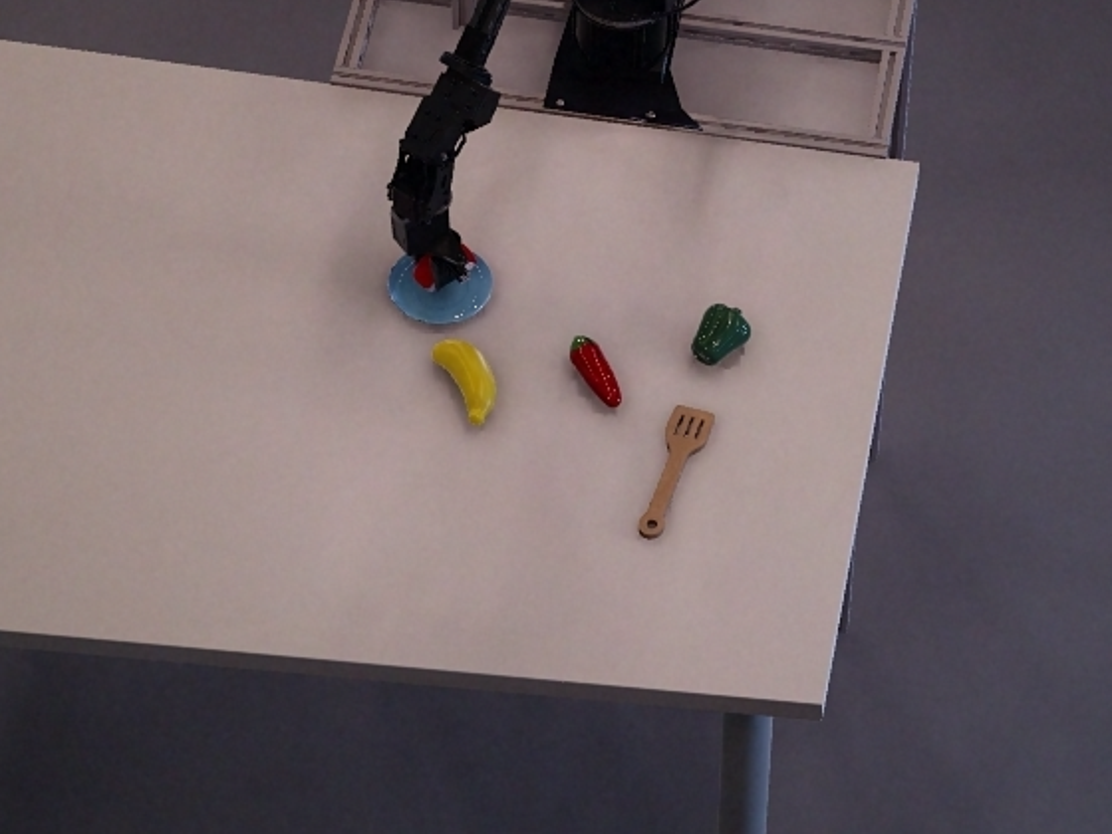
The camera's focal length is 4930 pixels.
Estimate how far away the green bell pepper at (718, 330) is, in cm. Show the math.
Real span ≈ 5.3 cm
Opposite edges: (691, 350), (740, 315)
Span in the image = √((740 - 691)² + (350 - 315)²) = 60 px
Distance = focal length · real span / span in the image = 4930 · 5.3 / 60 = 435.5 cm
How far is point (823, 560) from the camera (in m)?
4.235
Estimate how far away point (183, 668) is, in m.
5.065
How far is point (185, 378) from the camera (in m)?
4.360
